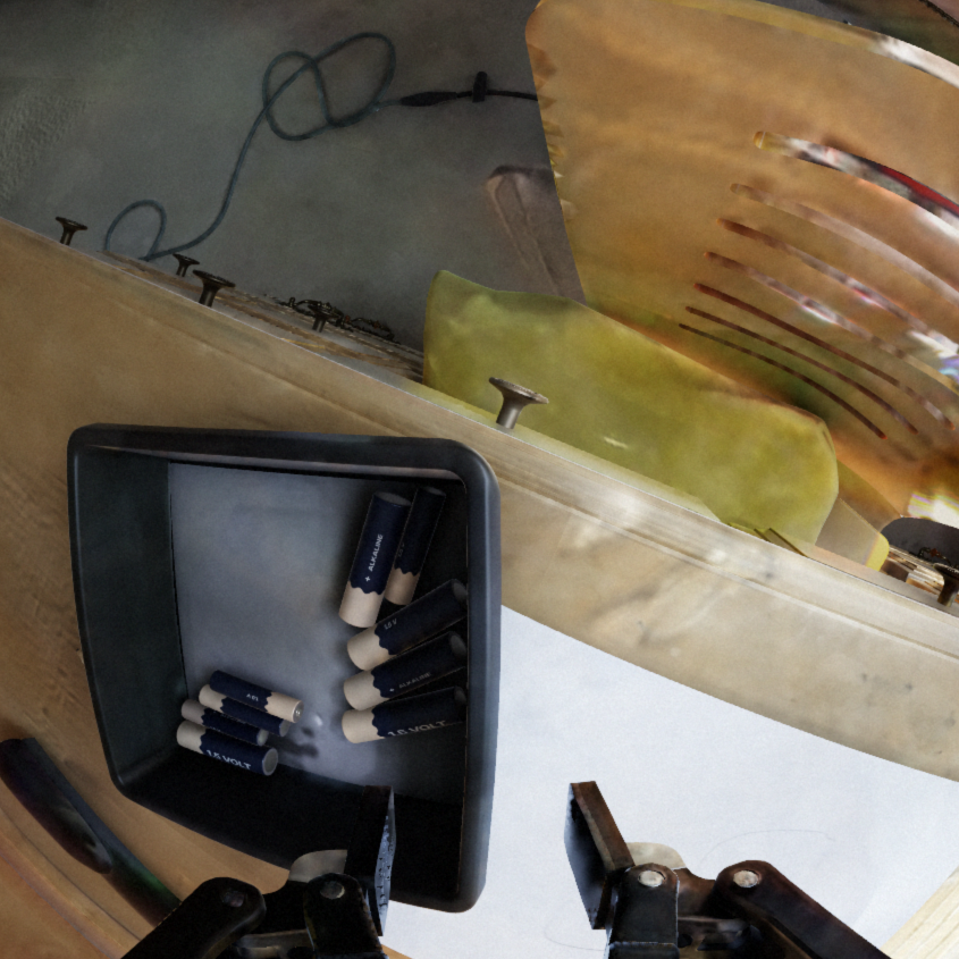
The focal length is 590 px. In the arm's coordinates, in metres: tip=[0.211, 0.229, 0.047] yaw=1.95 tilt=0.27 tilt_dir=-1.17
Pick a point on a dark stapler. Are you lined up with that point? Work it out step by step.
Dark stapler: at (34, 791)
Where the gripper would land: (523, 694)
Error right in the picture ≈ -0.297 m
Error up in the picture ≈ -0.143 m
Picture right, in the arm's axes = (cos(yaw), sin(yaw)) = (cos(1.95), sin(1.95)) = (-0.370, 0.929)
Picture up, in the arm's axes = (-sin(yaw), cos(yaw)) = (-0.929, -0.370)
Move = error right · picture right + error up · picture up = -0.297 · (-0.370, 0.929) + (-0.143) · (-0.929, -0.370) = (0.243, -0.223) m
Goal = tip + move = (0.211, 0.229) + (0.243, -0.223) = (0.454, 0.006) m
Length of the move = √(0.243² + (-0.223)²) = 0.330 m
Lined up (within 0.02 m)? 0.330 ≥ 0.02, so no
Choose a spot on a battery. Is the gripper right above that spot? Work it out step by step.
Battery: at (431, 503)
Where the gripper would land: (523, 694)
Error right in the picture ≈ -0.032 m
Error up in the picture ≈ 0.073 m
Picture right, in the arm's axes = (cos(yaw), sin(yaw)) = (cos(1.95), sin(1.95)) = (-0.370, 0.929)
Picture up, in the arm's axes = (-sin(yaw), cos(yaw)) = (-0.929, -0.370)
Move = error right · picture right + error up · picture up = -0.032 · (-0.370, 0.929) + 0.073 · (-0.929, -0.370) = (-0.056, -0.057) m
Goal = tip + move = (0.211, 0.229) + (-0.056, -0.057) = (0.155, 0.172) m
Length of the move = √((-0.056)² + (-0.057)²) = 0.080 m
Lined up (within 0.02 m)? 0.080 ≥ 0.02, so no
